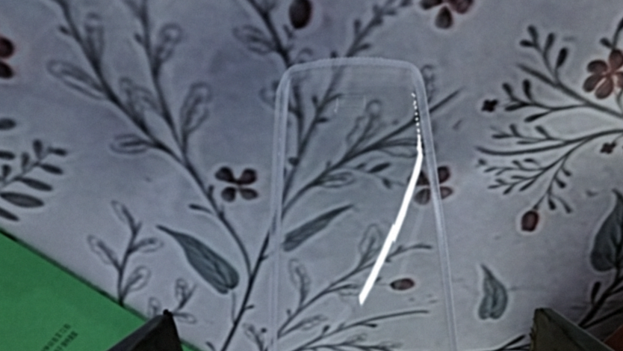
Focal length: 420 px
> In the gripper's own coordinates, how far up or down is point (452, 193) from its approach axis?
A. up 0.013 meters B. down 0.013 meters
A
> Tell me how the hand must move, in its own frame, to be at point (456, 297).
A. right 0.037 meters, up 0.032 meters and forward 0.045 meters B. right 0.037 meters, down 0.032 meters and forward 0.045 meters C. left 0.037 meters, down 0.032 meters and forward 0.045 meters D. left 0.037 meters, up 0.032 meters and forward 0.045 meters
B
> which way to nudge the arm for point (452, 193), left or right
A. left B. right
B
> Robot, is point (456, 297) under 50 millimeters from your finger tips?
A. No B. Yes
A
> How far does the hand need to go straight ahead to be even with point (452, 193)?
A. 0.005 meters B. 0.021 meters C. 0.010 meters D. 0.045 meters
D
